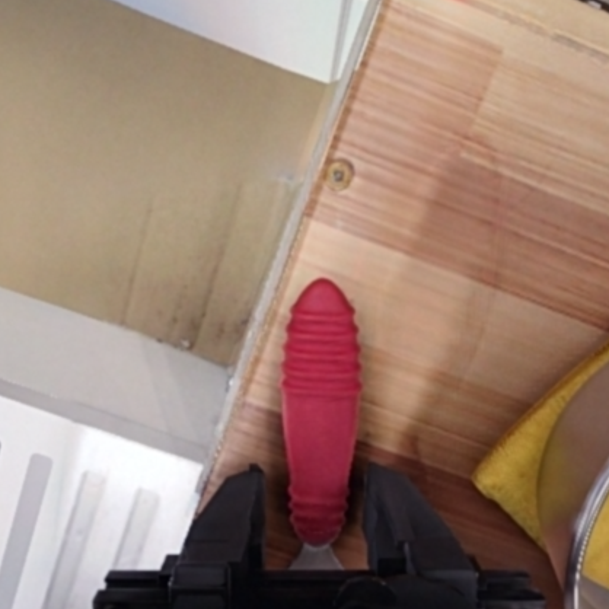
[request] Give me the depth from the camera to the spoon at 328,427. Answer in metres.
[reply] 0.138
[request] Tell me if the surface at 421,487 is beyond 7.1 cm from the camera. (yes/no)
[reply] Yes
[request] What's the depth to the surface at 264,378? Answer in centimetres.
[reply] 15.2
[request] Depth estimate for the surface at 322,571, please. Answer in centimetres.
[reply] 11.1
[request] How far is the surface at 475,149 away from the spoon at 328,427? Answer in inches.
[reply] 3.5
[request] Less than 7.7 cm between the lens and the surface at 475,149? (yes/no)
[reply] No
